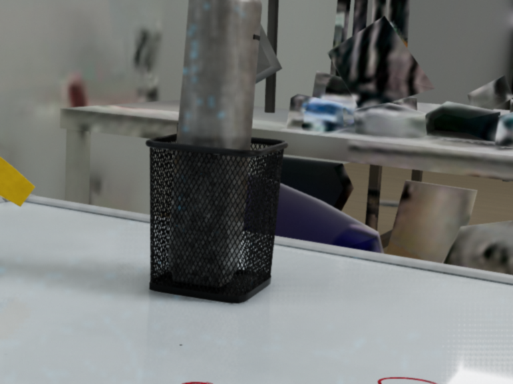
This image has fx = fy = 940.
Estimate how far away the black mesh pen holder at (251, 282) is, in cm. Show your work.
True size ≈ 10.6 cm
Edges: (210, 300), (216, 147)
Size in pixels = √((216 - 210)² + (300 - 147)²) = 153 px
Depth = focal length × true size / size in pixels = 940 × 10.6 / 153 = 65.1 cm
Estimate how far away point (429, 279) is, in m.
0.74
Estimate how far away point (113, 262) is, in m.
0.73
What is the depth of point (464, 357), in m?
0.56
